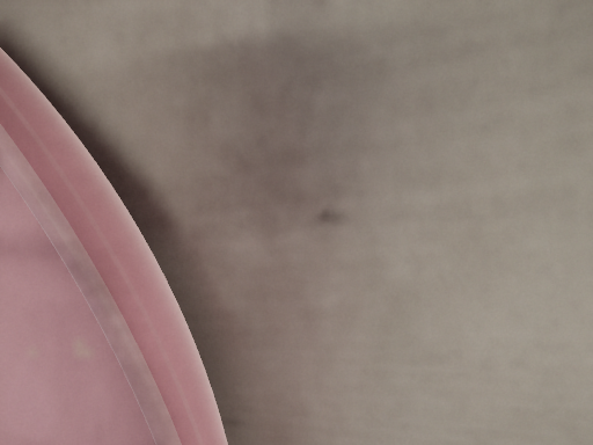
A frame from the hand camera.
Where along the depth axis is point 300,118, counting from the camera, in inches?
around 3.0 in
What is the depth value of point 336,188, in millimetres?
around 78 mm
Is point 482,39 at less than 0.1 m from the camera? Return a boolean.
true
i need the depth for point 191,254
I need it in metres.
around 0.092 m
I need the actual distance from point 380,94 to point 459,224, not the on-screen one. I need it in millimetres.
around 18 mm
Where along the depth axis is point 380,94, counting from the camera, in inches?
around 2.8 in
